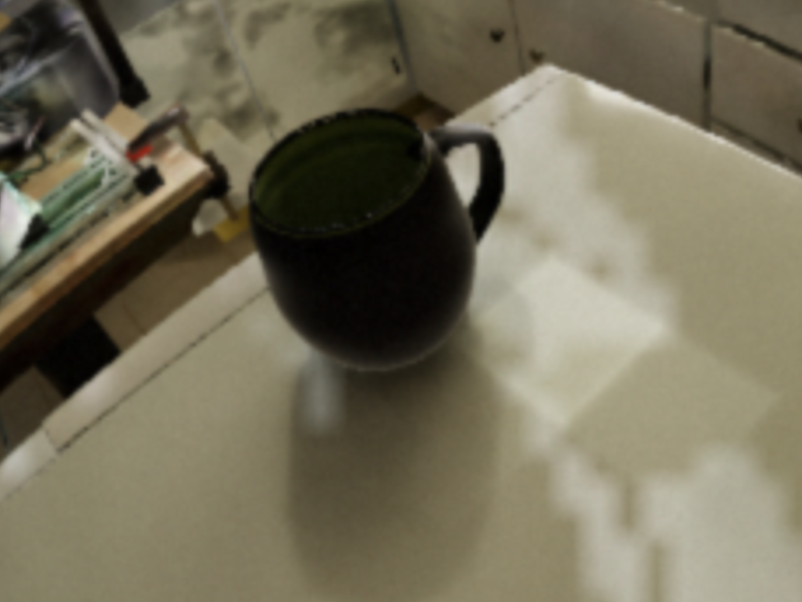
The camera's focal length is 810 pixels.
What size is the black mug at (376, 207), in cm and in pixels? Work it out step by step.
Physical span ≈ 12.6 cm
Opposite edges: (376, 108), (376, 371)
Span in the image = 371 − 108 = 263 px
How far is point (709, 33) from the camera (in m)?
1.236
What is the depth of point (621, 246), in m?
0.435
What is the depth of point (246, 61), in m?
1.893
